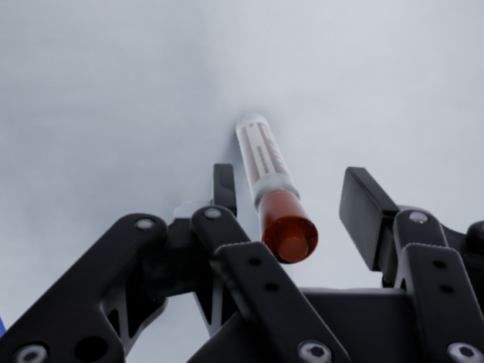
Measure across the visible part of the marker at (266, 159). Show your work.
Physical size ≈ 1.7 cm
Opposite edges: (244, 166), (281, 155)
Size in the image = √((281 − 244)² + (166 − 155)²) = 39 px
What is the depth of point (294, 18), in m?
0.227
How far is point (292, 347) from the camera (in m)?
0.076
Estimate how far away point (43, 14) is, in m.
0.221
